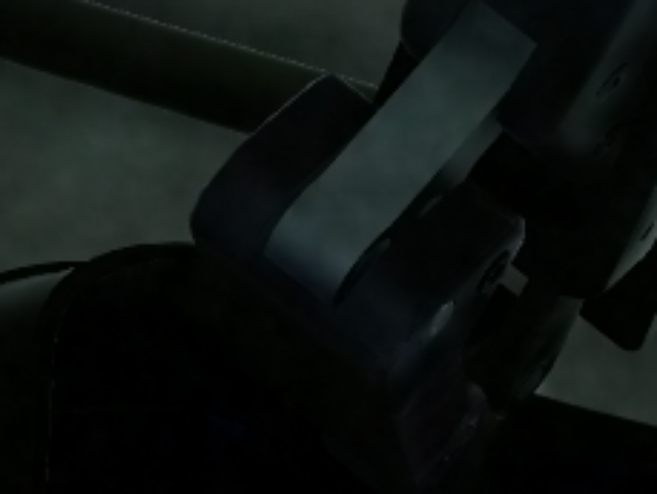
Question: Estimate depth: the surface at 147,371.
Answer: The depth is 0.600 metres.

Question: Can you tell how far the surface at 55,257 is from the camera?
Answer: 0.714 metres.

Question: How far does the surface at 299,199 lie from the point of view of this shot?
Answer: Maybe 0.409 metres.

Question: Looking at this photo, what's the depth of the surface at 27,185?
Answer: Somewhere near 0.710 metres.

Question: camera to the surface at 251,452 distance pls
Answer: Roughly 0.611 metres from the viewpoint.

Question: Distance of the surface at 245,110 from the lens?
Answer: I'd estimate 0.639 metres.

